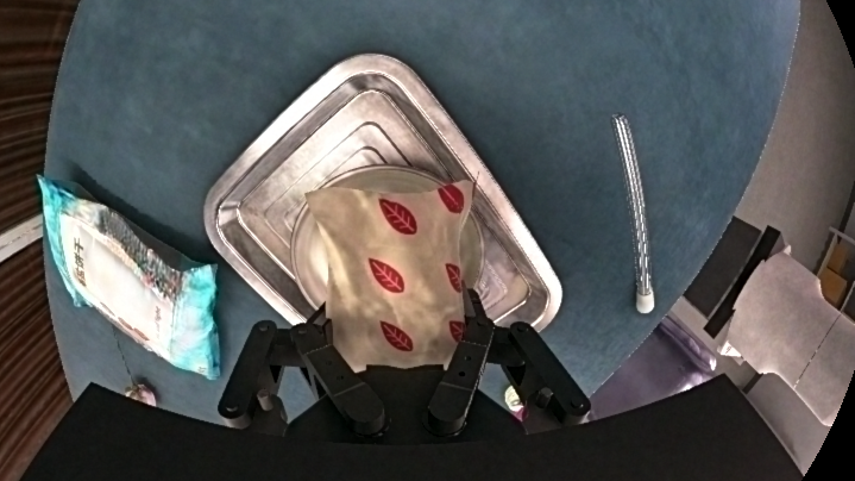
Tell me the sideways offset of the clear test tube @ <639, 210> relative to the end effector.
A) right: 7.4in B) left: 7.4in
A
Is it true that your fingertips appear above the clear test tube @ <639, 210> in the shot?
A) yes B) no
B
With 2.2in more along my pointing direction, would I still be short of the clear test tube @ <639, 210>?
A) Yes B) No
B
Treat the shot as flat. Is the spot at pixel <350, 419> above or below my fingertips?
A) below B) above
A
